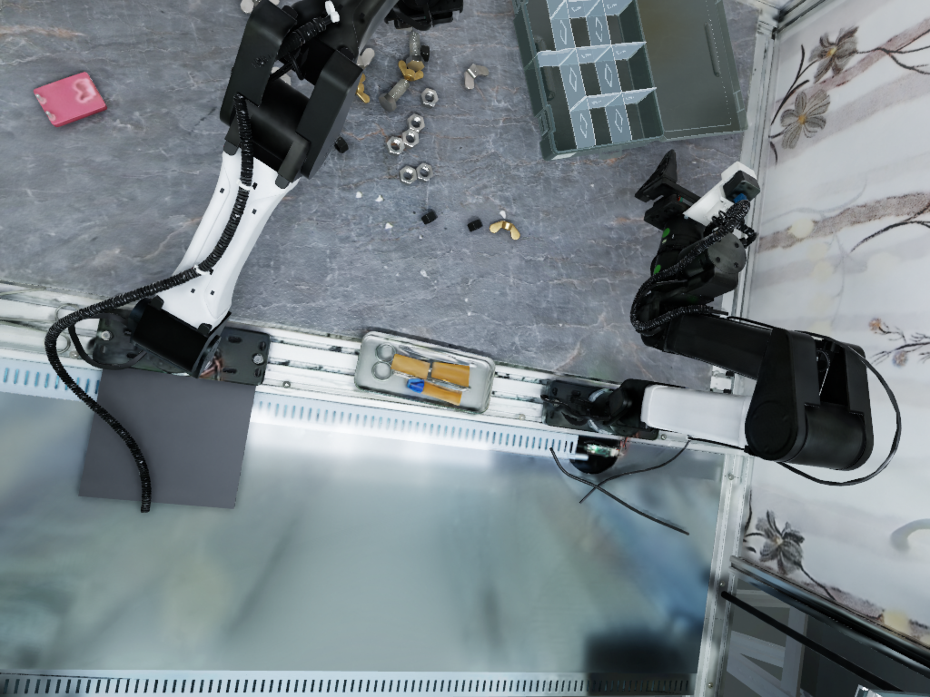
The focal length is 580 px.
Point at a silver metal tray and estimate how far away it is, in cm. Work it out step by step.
Position in the image: (485, 380)
Edge pixels: (358, 358), (492, 385)
Span in pixels = √((492 - 358)² + (385 - 358)²) = 137 px
Real span ≈ 20.2 cm
Distance from the camera = focal length × real span / span in pixels = 580 × 20.2 / 137 = 85.5 cm
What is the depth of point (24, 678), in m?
0.70
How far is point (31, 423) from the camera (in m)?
0.71
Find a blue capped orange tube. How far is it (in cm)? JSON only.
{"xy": [456, 398], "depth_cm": 85.4}
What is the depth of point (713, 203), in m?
0.76
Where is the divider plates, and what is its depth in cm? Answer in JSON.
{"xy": [610, 81], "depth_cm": 90.3}
